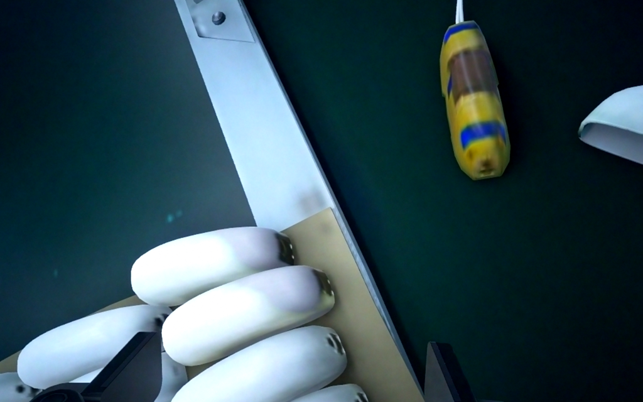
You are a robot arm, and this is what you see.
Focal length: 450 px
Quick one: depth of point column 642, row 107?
8.5in
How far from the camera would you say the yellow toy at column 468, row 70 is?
9.4in
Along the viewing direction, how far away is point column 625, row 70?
10.0in
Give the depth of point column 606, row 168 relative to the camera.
9.4in
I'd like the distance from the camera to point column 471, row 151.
9.4in
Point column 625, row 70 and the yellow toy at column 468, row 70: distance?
3.7in
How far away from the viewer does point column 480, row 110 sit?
9.1in
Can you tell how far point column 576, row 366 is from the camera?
8.4in
